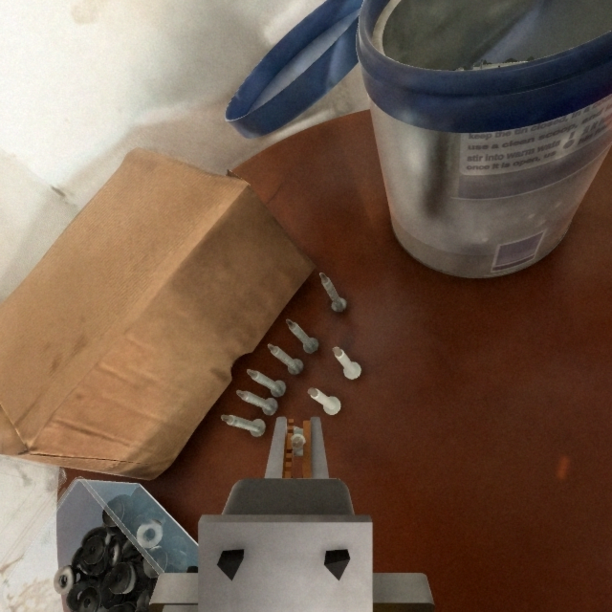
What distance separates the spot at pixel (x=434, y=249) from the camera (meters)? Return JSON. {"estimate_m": 0.253}
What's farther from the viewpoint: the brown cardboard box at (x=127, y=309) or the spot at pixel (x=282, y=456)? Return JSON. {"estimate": "brown cardboard box at (x=127, y=309)"}
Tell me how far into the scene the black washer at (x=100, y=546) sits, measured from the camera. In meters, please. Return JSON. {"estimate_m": 0.236}
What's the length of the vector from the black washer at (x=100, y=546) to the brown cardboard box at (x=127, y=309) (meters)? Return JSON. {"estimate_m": 0.162}
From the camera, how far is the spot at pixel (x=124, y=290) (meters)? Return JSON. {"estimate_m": 0.227}
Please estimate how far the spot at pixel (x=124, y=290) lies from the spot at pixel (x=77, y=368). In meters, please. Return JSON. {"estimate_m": 0.054}
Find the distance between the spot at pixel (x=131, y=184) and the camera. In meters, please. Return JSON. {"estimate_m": 0.277}
